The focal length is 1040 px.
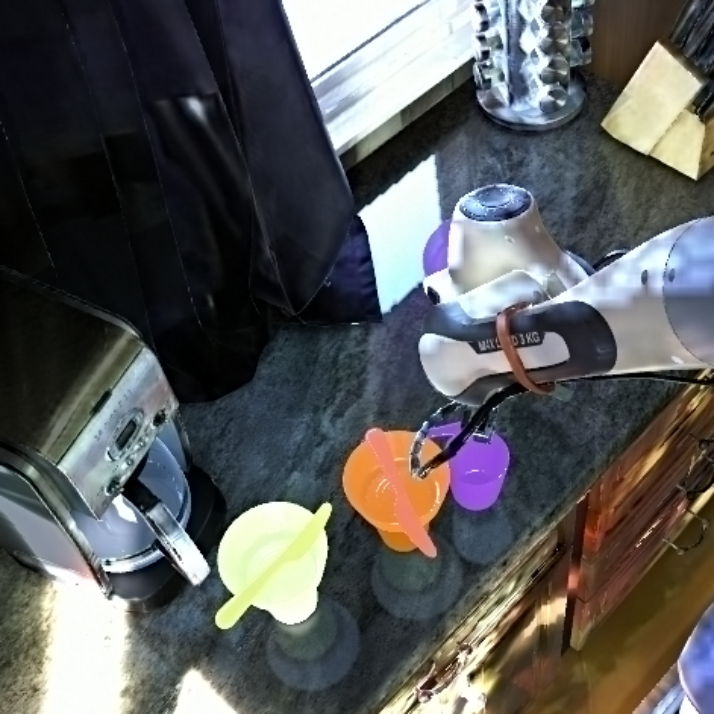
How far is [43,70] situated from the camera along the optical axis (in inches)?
42.86

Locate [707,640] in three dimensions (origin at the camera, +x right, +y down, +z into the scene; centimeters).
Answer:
(28.4, 22.9, 84.6)

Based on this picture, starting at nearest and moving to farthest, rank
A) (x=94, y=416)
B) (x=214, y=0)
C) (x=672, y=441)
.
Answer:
(x=94, y=416) < (x=214, y=0) < (x=672, y=441)

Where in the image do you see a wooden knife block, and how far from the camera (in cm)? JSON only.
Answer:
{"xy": [670, 123], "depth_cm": 150.2}

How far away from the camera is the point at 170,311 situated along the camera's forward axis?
140.4 centimetres

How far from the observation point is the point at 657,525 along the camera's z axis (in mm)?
1829

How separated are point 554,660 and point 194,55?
1194mm

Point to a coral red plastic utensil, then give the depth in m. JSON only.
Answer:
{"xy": [375, 438], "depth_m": 1.195}

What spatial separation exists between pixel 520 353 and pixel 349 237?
76.8 centimetres

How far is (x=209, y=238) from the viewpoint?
1.391 meters

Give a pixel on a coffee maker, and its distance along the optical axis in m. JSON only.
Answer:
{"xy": [68, 393], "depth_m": 1.025}

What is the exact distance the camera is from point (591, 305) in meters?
0.763

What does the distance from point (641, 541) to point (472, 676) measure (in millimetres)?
478

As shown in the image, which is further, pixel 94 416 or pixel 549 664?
pixel 549 664

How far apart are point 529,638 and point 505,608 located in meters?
0.234

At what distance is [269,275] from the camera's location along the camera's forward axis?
143.9 centimetres

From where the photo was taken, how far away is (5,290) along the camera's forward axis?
1095 millimetres

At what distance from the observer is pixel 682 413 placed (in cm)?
152.8

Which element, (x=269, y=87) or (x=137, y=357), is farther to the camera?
(x=269, y=87)

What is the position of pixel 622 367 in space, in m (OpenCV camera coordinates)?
(0.197, 0.008, 0.770)
